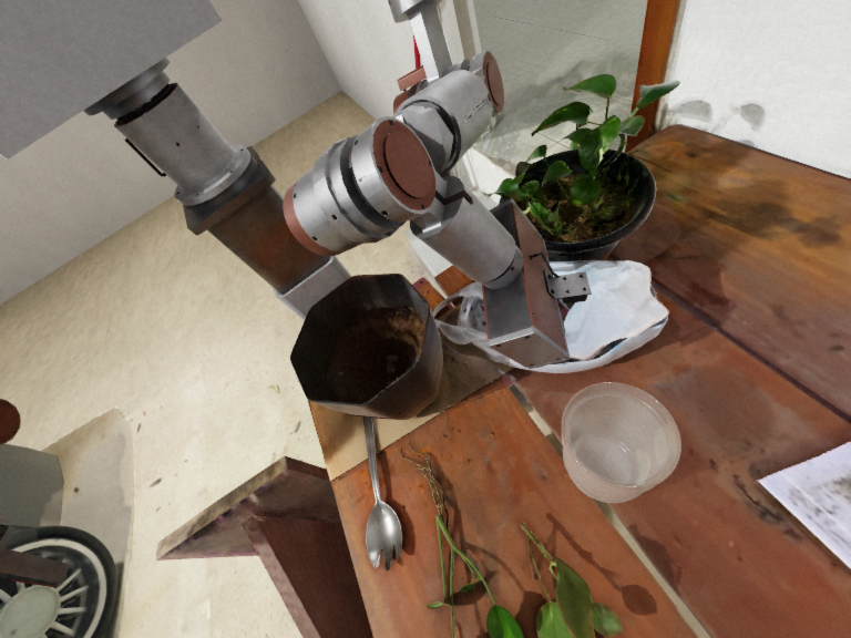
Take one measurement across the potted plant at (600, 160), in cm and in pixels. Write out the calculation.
Real size ≈ 18.1 cm
Edges: (545, 118), (654, 201)
Apparent size = √((654 − 545)² + (201 − 118)²) = 137 px
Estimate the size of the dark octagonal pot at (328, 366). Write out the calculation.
Real size ≈ 18.8 cm
Edges: (293, 346), (442, 346)
Apparent size = 442 − 293 = 149 px
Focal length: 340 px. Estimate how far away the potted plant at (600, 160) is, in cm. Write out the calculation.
Distance = focal length × real size ÷ apparent size = 340 × 18.1 ÷ 137 = 44.9 cm
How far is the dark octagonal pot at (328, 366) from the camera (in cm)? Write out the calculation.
Distance = focal length × real size ÷ apparent size = 340 × 18.8 ÷ 149 = 42.9 cm
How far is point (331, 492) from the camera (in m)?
0.58
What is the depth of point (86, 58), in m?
0.35
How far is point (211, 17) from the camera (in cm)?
38.2
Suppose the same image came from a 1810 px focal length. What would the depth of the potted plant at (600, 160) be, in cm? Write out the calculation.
Distance = focal length × real size ÷ apparent size = 1810 × 18.1 ÷ 137 = 239.1 cm
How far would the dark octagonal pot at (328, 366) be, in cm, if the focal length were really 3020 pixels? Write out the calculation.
Distance = focal length × real size ÷ apparent size = 3020 × 18.8 ÷ 149 = 381.0 cm
